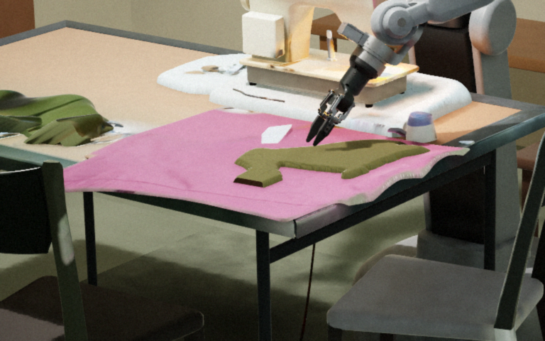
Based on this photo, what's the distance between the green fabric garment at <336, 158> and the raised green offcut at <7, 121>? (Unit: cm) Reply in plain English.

Around 75 centimetres, point to point.

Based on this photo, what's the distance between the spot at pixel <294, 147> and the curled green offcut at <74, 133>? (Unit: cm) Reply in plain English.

Around 48 centimetres, point to point.

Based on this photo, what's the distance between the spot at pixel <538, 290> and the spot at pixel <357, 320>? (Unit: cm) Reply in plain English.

Around 42 centimetres, point to point.

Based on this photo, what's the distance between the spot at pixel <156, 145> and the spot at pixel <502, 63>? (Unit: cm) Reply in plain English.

Around 95 centimetres, point to point.

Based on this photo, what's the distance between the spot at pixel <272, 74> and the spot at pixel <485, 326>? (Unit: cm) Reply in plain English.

Around 79 centimetres, point to point.

